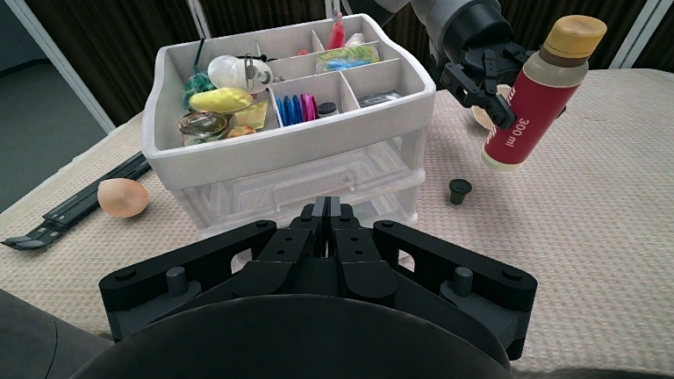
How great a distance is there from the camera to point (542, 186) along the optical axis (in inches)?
15.99

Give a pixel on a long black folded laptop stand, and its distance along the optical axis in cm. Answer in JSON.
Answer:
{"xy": [135, 164], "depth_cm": 53.0}

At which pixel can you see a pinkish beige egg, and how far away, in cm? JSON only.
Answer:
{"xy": [111, 193], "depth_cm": 39.7}

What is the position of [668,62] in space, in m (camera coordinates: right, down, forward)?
(0.841, -0.322, 0.671)

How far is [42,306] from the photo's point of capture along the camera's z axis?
0.33 m

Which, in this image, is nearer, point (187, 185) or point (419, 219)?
point (187, 185)

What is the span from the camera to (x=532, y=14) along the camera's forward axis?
2.773 ft

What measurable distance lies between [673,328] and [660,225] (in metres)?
0.15

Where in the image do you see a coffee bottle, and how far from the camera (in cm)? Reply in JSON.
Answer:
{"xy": [544, 76], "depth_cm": 24.9}

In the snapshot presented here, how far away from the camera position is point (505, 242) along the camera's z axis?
13.40 inches

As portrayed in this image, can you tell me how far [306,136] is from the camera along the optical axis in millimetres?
183

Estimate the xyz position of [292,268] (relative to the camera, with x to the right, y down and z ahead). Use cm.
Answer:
(-1.2, 2.1, 7.0)

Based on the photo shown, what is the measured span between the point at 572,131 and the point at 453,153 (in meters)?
0.24

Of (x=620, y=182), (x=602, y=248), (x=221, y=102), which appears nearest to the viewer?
(x=221, y=102)

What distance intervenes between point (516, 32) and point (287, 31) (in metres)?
1.00

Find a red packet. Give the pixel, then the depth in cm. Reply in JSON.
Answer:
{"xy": [336, 33], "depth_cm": 25.3}

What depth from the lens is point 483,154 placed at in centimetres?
35.8

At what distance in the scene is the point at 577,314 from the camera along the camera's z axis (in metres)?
0.27

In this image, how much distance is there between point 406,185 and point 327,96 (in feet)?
0.35

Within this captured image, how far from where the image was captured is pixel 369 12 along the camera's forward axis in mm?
375

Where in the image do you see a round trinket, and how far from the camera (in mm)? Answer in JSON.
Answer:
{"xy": [208, 130], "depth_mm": 201}

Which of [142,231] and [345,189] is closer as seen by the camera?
[345,189]
